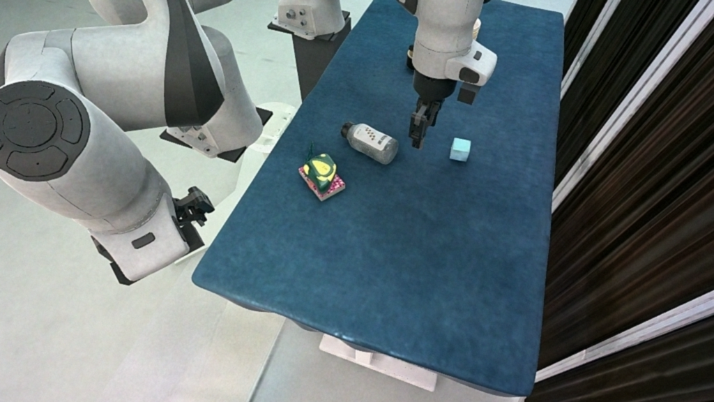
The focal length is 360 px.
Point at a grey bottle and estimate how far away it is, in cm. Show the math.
Location: (371, 144)
Opposite edges: (347, 131), (395, 154)
Apparent size = sqrt((395 - 347)^2 + (154 - 131)^2) = 53 px
Physical size: about 11.7 cm
Depth = focal length * physical size / apparent size = 360 * 11.7 / 53 = 79.5 cm
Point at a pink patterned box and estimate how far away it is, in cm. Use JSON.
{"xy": [335, 188], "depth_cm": 74.5}
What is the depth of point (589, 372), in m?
0.812
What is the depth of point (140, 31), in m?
0.321
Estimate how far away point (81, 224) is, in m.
0.348
